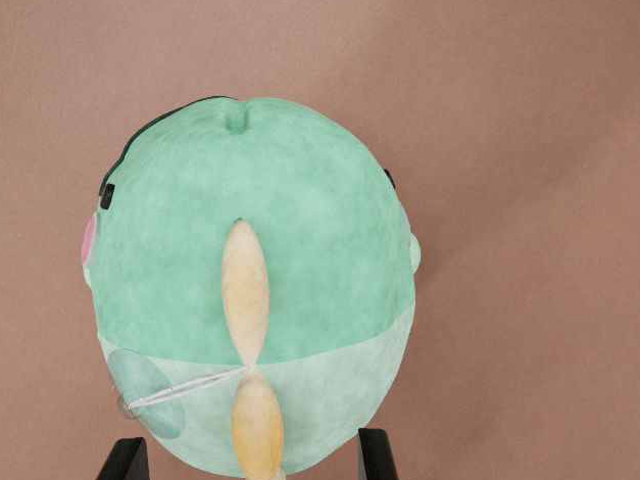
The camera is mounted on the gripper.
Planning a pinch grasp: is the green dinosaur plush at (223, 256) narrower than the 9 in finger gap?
Yes.
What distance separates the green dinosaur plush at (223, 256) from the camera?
18.5 cm.
